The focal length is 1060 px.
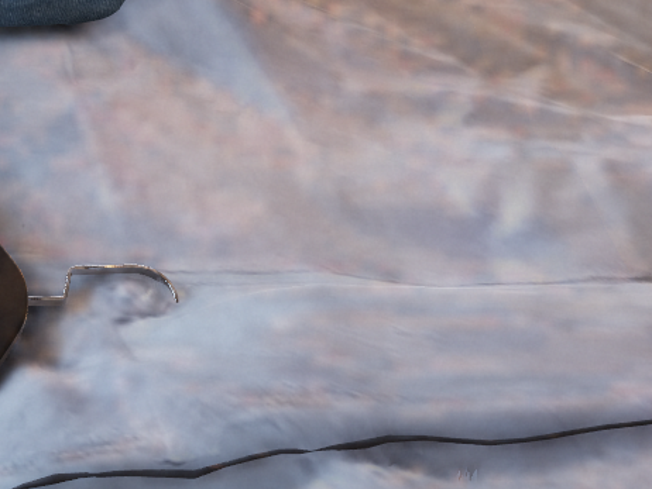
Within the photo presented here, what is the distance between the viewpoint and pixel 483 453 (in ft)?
2.121

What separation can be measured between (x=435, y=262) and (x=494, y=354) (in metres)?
0.153

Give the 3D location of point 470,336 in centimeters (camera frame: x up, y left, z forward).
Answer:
(-6.2, -9.8, 71.4)

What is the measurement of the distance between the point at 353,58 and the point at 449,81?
0.343 feet

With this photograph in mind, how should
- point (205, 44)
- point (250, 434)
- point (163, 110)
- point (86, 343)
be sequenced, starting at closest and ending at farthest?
point (250, 434) < point (86, 343) < point (163, 110) < point (205, 44)

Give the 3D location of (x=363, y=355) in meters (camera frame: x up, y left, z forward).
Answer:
(-0.071, -0.024, 0.678)

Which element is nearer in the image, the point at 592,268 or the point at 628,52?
the point at 592,268

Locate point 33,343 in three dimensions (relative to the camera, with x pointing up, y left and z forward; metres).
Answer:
(-0.061, 0.182, 0.669)

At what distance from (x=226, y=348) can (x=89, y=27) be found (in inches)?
15.00

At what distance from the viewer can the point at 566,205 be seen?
92.4 centimetres

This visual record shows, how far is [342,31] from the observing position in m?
0.990

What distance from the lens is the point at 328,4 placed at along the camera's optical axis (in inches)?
41.20

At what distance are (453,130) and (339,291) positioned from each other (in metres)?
0.297

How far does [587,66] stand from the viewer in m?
1.129

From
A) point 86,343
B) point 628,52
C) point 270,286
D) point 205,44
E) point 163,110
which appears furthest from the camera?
point 628,52

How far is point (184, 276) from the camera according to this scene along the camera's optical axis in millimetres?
742

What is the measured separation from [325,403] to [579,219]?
1.274ft

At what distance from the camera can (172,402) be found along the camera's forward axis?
0.602 metres

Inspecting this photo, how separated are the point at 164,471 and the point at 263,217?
0.277m

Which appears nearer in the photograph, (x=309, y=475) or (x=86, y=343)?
(x=309, y=475)

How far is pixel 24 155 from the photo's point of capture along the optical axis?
0.782m

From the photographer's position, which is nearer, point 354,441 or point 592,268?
point 354,441

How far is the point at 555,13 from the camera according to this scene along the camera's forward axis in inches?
45.95
